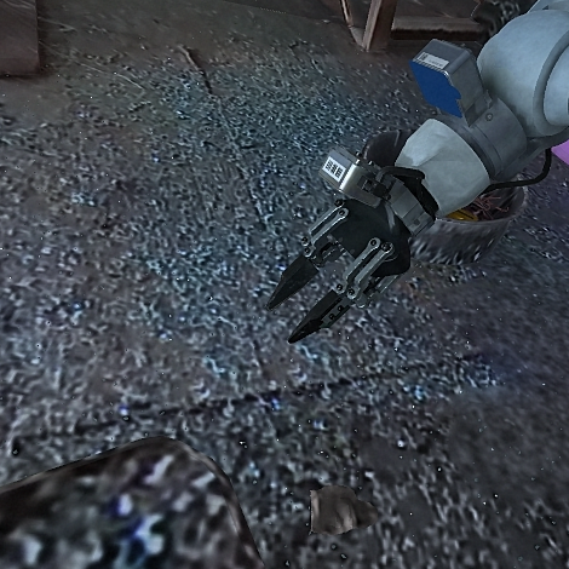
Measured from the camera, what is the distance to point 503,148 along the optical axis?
0.415m

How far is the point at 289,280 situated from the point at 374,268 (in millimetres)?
90

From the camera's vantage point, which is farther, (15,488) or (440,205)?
(440,205)

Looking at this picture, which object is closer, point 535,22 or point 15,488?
point 15,488

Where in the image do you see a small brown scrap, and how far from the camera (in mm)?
(340, 512), 427 mm

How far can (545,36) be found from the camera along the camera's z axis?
1.299 ft

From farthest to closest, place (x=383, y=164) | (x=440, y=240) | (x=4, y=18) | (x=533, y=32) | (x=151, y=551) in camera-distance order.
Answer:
(x=4, y=18) > (x=383, y=164) > (x=440, y=240) > (x=533, y=32) > (x=151, y=551)

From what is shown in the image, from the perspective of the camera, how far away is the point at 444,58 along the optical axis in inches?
14.85

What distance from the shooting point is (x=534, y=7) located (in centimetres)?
45.5

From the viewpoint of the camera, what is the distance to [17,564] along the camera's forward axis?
155 millimetres

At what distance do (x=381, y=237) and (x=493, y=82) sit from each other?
0.495 feet

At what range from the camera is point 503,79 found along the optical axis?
1.368 feet

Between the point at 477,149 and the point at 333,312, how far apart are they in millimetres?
174

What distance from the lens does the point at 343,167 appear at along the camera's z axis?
0.399 m

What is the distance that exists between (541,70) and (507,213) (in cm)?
35.9

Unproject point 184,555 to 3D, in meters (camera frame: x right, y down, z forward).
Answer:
(-0.031, 0.085, 0.162)

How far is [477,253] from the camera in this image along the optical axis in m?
0.679

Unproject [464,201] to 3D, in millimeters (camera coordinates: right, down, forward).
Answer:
(149, -68, 433)
